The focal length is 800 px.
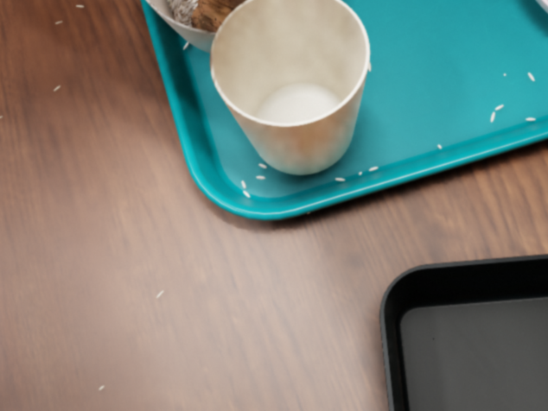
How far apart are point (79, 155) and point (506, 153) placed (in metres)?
0.246

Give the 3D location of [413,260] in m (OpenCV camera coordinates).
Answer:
(0.075, 0.029, 0.429)

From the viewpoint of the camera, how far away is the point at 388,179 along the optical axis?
1.393ft

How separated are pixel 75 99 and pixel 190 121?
0.082m

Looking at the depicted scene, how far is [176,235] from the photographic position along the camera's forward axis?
449 millimetres

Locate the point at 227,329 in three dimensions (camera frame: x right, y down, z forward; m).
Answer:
(-0.025, 0.066, 0.427)

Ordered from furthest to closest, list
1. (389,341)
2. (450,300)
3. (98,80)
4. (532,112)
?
(98,80) > (532,112) > (450,300) > (389,341)

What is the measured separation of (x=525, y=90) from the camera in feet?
1.480

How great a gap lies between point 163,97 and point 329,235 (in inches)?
5.25

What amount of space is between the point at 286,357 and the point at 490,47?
212 mm

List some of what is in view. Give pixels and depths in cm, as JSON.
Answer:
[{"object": "white grey bowl", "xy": [206, 42], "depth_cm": 44.9}, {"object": "white cup", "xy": [311, 85], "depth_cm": 45.9}]

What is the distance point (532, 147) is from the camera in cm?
44.3

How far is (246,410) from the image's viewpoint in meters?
0.411

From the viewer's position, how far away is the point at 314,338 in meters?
0.420

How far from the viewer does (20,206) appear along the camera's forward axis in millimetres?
467

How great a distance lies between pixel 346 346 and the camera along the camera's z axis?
1.368ft

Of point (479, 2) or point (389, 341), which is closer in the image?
point (389, 341)

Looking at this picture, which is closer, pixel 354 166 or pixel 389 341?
pixel 389 341
